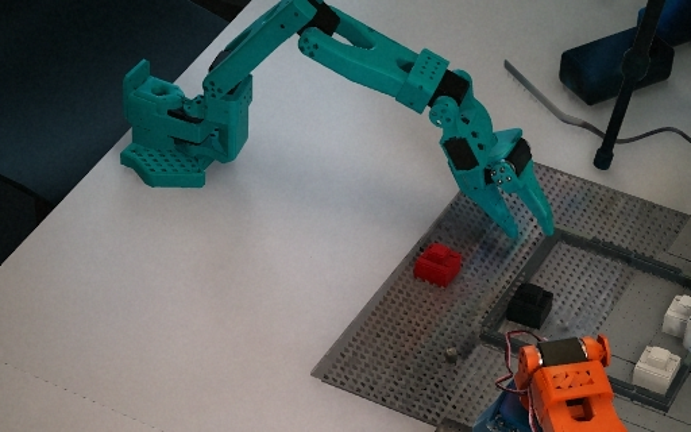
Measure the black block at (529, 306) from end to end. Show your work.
True size ≈ 3.8 cm
Edges: (523, 325), (536, 285)
Size in pixels = √((536 - 523)² + (325 - 285)²) = 42 px
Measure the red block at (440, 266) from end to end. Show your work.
True size ≈ 4.0 cm
Edges: (419, 257), (457, 273)
Size in pixels = √((457 - 419)² + (273 - 257)²) = 41 px
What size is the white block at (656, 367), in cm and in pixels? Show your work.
True size ≈ 3.8 cm
Edges: (649, 389), (663, 348)
Size in pixels = √((663 - 649)² + (389 - 348)²) = 43 px
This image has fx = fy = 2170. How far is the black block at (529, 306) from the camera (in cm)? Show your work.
Distance from the camera = focal length × true size / size in pixels = 2170 × 3.8 / 42 = 196.3 cm
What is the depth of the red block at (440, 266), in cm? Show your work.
Distance from the camera = focal length × true size / size in pixels = 2170 × 4.0 / 41 = 211.7 cm
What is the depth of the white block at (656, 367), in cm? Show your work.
Distance from the camera = focal length × true size / size in pixels = 2170 × 3.8 / 43 = 191.8 cm
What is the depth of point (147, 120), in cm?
210.0
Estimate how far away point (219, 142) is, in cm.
210.4
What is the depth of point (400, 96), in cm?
197.2
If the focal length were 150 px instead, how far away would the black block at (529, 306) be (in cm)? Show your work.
Distance from the camera = focal length × true size / size in pixels = 150 × 3.8 / 42 = 13.6 cm
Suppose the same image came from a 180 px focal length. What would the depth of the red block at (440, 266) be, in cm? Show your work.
Distance from the camera = focal length × true size / size in pixels = 180 × 4.0 / 41 = 17.6 cm
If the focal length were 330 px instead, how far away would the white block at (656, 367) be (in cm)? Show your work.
Distance from the camera = focal length × true size / size in pixels = 330 × 3.8 / 43 = 29.2 cm
